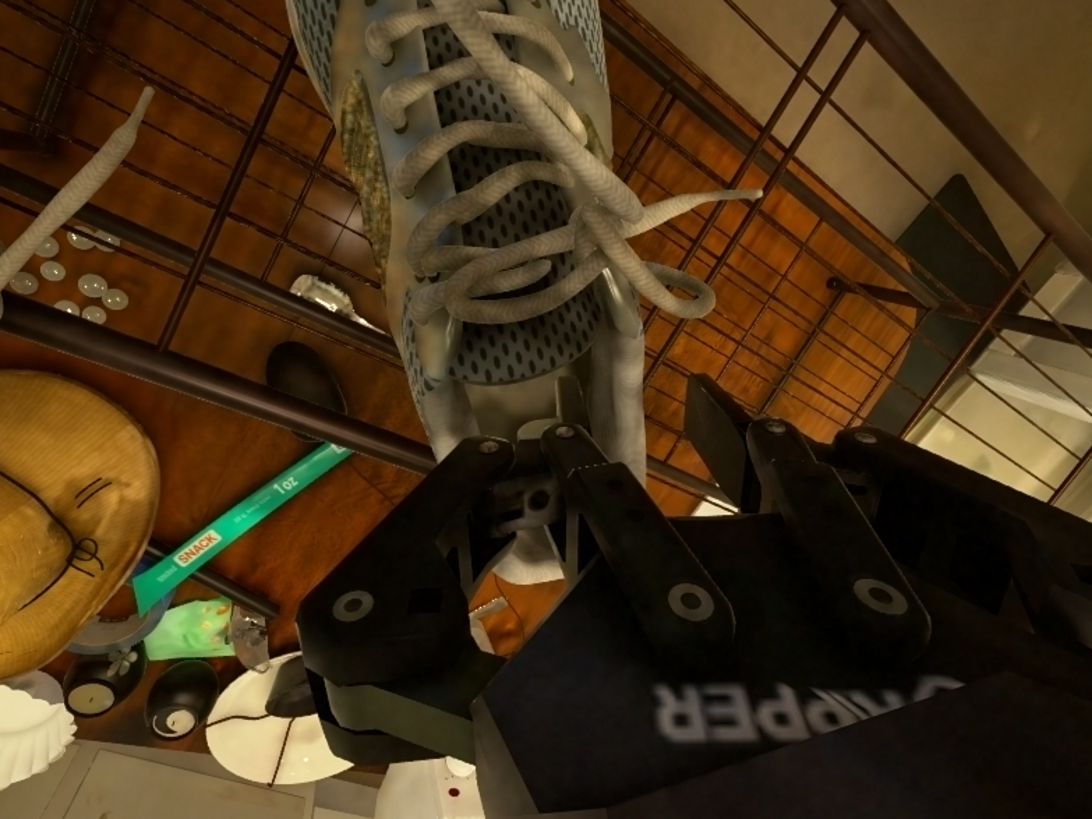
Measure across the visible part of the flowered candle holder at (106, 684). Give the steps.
Actual span ≈ 5.8 cm
Endpoints: (100, 654), (111, 709)
Span in pixels = √((111 − 100)² + (709 − 654)²) = 56 px
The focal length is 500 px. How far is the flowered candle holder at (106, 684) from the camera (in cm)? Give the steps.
Distance = focal length × actual span ÷ span in pixels = 500 × 5.8 ÷ 56 = 51.8 cm
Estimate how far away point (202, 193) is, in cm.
45.2
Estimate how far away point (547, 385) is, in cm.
21.5
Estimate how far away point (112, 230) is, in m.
0.321
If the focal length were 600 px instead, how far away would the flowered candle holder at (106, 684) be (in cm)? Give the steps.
Distance = focal length × actual span ÷ span in pixels = 600 × 5.8 ÷ 56 = 62.1 cm
